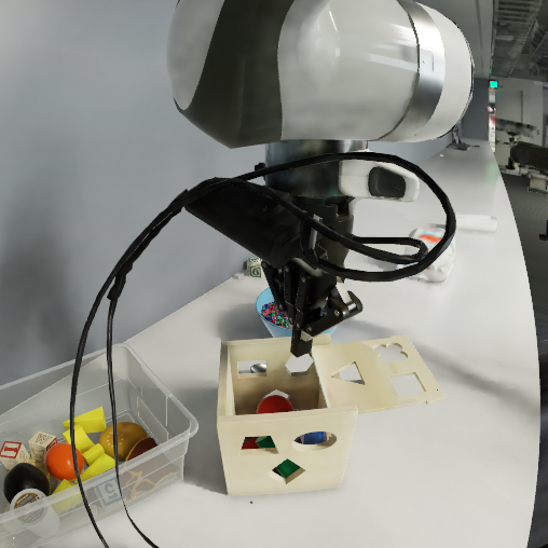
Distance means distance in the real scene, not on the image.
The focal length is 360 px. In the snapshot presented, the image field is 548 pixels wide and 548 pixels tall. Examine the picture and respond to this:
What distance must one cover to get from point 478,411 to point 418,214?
44.95 inches

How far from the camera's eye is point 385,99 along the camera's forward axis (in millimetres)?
158

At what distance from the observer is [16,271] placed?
1.515ft

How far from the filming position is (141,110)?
1.973ft

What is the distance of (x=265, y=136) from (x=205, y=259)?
70.4cm

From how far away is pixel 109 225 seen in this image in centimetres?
60.1

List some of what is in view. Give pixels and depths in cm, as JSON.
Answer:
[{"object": "wooden shape sorter cube", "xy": [324, 380], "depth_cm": 39.4}]

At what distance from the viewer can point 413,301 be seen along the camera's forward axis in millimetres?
809

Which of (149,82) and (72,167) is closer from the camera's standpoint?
(72,167)

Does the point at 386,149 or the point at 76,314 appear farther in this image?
the point at 386,149

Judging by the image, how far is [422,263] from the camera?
0.18m

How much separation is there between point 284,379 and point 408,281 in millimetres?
562

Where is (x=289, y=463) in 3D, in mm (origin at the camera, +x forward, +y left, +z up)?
(391, -24, -224)

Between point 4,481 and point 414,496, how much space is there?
19.46 inches

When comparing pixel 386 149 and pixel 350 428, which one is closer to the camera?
pixel 350 428

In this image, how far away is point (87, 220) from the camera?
560mm

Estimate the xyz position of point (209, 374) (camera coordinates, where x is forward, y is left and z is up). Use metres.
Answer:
(0.599, 0.108, -0.174)

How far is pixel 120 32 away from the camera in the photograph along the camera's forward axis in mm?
511
